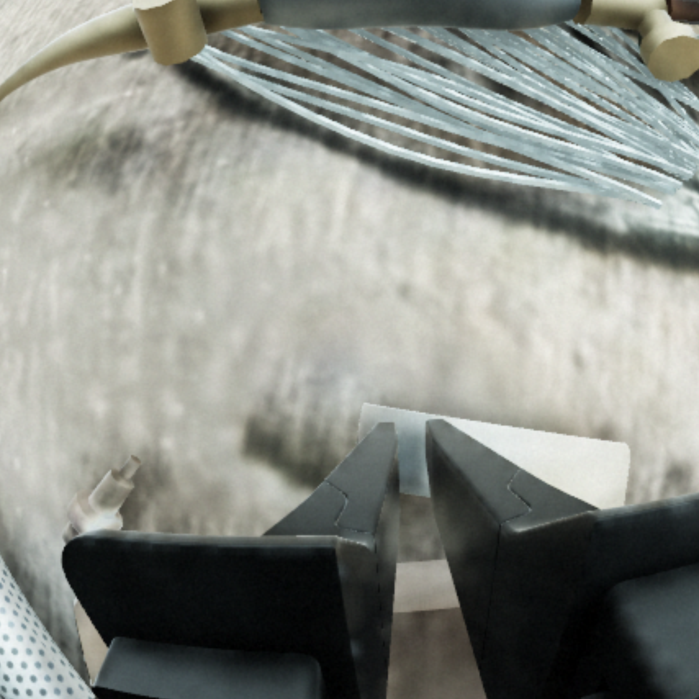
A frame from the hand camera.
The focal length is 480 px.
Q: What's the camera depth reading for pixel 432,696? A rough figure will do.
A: 3 inches
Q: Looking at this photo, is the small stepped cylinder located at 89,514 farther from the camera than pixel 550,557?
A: yes
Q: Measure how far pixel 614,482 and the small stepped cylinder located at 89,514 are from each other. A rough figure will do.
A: 6 inches
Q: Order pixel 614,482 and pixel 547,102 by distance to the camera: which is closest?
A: pixel 614,482
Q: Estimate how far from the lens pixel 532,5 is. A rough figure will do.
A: 5 inches
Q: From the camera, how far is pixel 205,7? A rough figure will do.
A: 5 inches
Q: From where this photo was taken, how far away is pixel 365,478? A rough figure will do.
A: 3 inches
